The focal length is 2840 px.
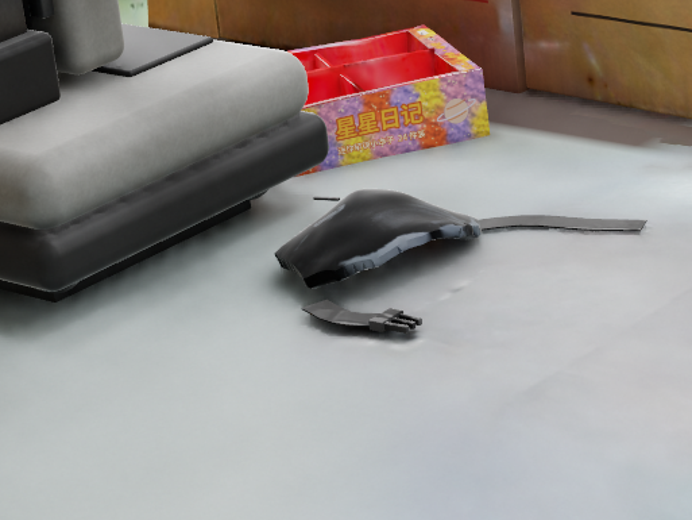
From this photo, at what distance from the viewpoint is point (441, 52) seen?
3777mm

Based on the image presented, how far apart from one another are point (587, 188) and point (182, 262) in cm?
50.9

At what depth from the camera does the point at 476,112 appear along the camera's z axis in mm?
3703

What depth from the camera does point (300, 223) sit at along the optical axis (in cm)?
349.2

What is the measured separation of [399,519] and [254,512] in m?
0.149

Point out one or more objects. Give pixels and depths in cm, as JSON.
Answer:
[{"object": "black bag", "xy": [394, 227], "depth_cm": 326.3}]

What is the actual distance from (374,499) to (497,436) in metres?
0.168

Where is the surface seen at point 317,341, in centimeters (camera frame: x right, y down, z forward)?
(-3.1, 9.0, 313.8)

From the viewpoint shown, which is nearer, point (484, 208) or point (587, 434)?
point (587, 434)

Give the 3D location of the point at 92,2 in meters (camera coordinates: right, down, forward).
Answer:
(-0.304, -0.309, 3.399)

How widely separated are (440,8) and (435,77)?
268mm

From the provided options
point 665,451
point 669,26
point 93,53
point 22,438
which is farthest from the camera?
point 669,26

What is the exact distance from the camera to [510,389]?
2957 millimetres

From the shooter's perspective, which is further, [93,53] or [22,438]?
[93,53]

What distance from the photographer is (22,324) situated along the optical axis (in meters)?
3.283

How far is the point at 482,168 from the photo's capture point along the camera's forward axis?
11.827 feet

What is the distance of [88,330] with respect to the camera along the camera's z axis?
3.244m

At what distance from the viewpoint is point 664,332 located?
3050 millimetres
